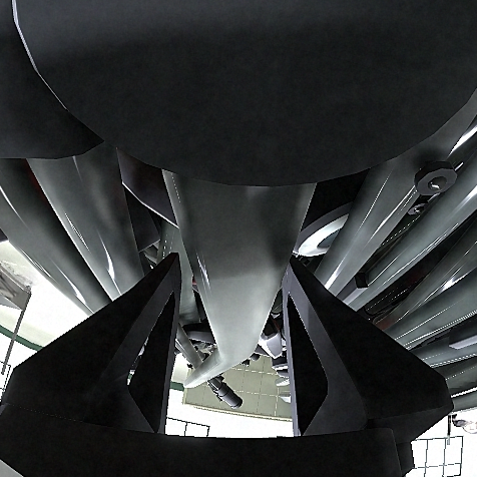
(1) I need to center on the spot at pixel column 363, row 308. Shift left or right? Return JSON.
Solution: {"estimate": "right"}
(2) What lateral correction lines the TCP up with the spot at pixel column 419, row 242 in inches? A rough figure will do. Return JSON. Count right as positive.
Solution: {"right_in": 4}
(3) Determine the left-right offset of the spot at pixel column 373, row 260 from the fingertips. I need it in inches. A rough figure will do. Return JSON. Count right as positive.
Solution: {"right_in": 5}
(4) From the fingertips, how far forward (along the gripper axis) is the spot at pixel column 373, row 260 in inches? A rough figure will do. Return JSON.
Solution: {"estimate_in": 6}
